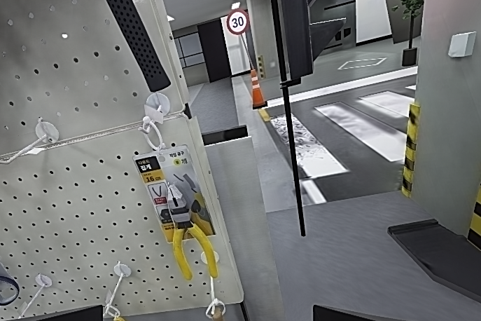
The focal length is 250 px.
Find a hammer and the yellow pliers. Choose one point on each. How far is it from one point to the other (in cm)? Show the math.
Hammer: pixel (122, 9), depth ≈ 22.3 cm
Yellow pliers: pixel (189, 204), depth ≈ 31.6 cm
Difference in the image plane ≈ 19.6 cm
Depth difference = 31.6 - 22.3 = 9.3 cm
Total distance = √(difference in the image plane² + depth difference²) = √(19.6² + 9.3²) = 21.7 cm
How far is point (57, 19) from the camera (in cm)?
29.9
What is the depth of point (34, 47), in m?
0.31
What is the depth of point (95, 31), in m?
0.30
